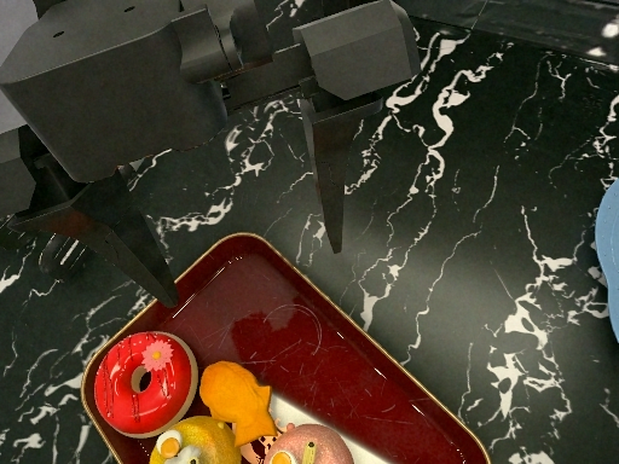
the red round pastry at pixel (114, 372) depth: 30.1 cm.
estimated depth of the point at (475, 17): 43.2 cm.
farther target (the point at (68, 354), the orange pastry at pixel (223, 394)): The point at (68, 354).
